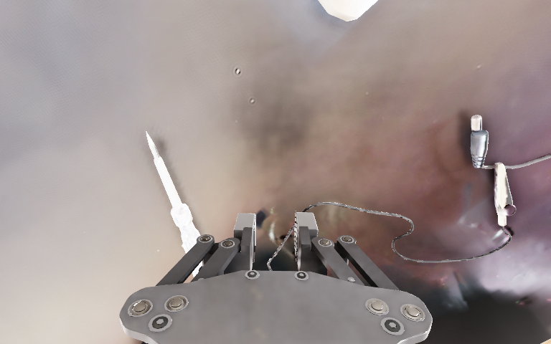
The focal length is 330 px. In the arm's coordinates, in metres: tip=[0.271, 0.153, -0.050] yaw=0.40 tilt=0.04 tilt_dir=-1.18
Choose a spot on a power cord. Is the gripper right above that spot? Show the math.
Power cord: at (478, 151)
Spot straight below the gripper: (275, 181)
Error right in the image ≈ 0.118 m
Error up in the image ≈ 0.026 m
Image right, in the arm's axes = (cos(yaw), sin(yaw)) = (cos(0.40), sin(0.40)) = (0.921, 0.389)
Image up, in the arm's axes = (-sin(yaw), cos(yaw)) = (-0.389, 0.921)
Move = error right × image right + error up × image up = 0.118 × (0.921, 0.389) + 0.026 × (-0.389, 0.921) = (0.099, 0.070) m
New position = tip + move = (0.271, 0.153) + (0.099, 0.070) = (0.370, 0.223) m
Length of the move = √(0.099² + 0.070²) = 0.121 m
Lined up (within 0.02 m)? 0.121 ≥ 0.02, so no
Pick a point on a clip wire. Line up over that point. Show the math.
Clip wire: at (504, 203)
Spot straight below the gripper: (275, 181)
Error right in the image ≈ 0.144 m
Error up in the image ≈ -0.009 m
Image right, in the arm's axes = (cos(yaw), sin(yaw)) = (cos(0.40), sin(0.40)) = (0.921, 0.389)
Image up, in the arm's axes = (-sin(yaw), cos(yaw)) = (-0.389, 0.921)
Move = error right × image right + error up × image up = 0.144 × (0.921, 0.389) + (-0.009) × (-0.389, 0.921) = (0.136, 0.048) m
New position = tip + move = (0.271, 0.153) + (0.136, 0.048) = (0.407, 0.201) m
Length of the move = √(0.136² + 0.048²) = 0.144 m
Lined up before the move (within 0.02 m)? 0.144 ≥ 0.02, so no
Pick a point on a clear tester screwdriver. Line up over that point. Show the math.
Clear tester screwdriver: at (190, 233)
Spot straight below the gripper: (275, 181)
Error right in the image ≈ -0.055 m
Error up in the image ≈ -0.033 m
Image right, in the arm's axes = (cos(yaw), sin(yaw)) = (cos(0.40), sin(0.40)) = (0.921, 0.389)
Image up, in the arm's axes = (-sin(yaw), cos(yaw)) = (-0.389, 0.921)
Move = error right × image right + error up × image up = -0.055 × (0.921, 0.389) + (-0.033) × (-0.389, 0.921) = (-0.038, -0.052) m
New position = tip + move = (0.271, 0.153) + (-0.038, -0.052) = (0.233, 0.101) m
Length of the move = √((-0.038)² + (-0.052)²) = 0.064 m
Lined up before the move (within 0.02 m)? 0.064 ≥ 0.02, so no
